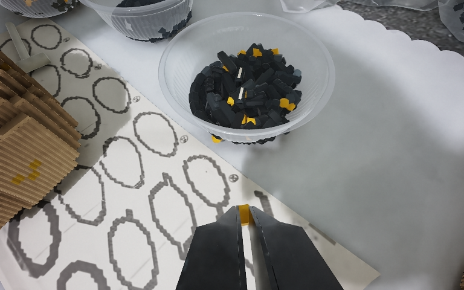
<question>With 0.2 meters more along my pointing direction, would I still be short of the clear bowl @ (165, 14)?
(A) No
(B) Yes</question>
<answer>A</answer>
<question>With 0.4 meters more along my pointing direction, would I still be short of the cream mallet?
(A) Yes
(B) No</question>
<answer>B</answer>
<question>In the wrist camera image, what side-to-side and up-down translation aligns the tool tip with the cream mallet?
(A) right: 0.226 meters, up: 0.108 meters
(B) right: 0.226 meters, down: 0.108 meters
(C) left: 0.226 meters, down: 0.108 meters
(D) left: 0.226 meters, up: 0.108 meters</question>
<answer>D</answer>
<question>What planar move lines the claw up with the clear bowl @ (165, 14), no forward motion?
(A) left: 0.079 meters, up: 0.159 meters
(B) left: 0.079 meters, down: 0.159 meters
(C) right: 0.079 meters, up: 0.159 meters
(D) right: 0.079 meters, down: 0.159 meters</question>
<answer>A</answer>
